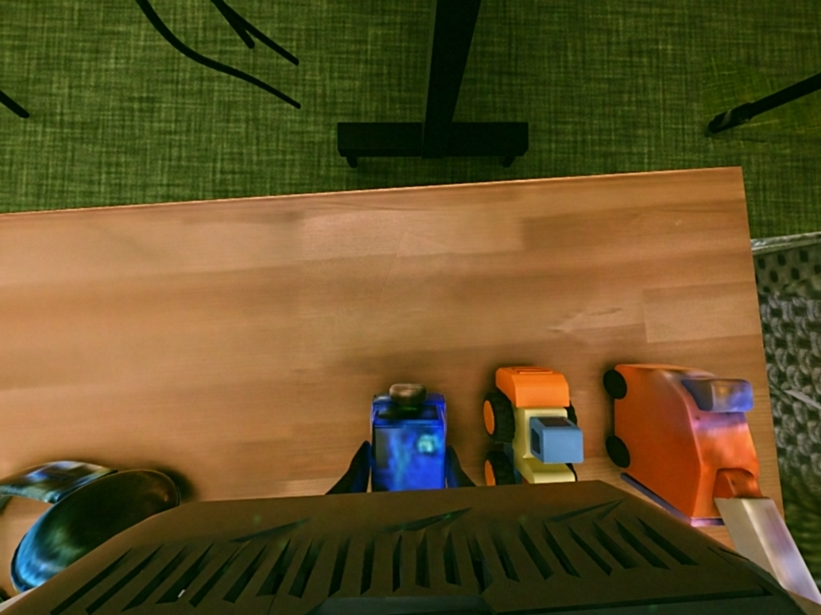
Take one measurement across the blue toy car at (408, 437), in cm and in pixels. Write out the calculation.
Physical span: about 4.1 cm
Edges: (371, 437), (445, 437)
Span in the image = 445 - 371 = 74 px
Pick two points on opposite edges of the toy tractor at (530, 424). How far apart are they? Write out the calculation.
Physical span: about 6.0 cm
Edges: (485, 426), (577, 423)
Span in the image = sqrt((577 - 485)^2 + (426 - 423)^2) = 92 px
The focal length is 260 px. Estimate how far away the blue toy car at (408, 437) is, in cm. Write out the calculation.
Depth = focal length * physical span / span in the image = 260 * 4.1 / 74 = 14.4 cm
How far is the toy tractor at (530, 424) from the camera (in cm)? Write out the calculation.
Depth = focal length * physical span / span in the image = 260 * 6.0 / 92 = 17.0 cm
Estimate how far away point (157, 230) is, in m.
0.203
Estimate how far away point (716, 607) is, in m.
0.023
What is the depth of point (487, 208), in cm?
20.8
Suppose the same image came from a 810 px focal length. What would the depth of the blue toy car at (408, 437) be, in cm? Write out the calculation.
Depth = focal length * physical span / span in the image = 810 * 4.1 / 74 = 44.9 cm
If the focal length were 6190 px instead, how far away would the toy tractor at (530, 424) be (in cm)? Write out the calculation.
Depth = focal length * physical span / span in the image = 6190 * 6.0 / 92 = 403.7 cm
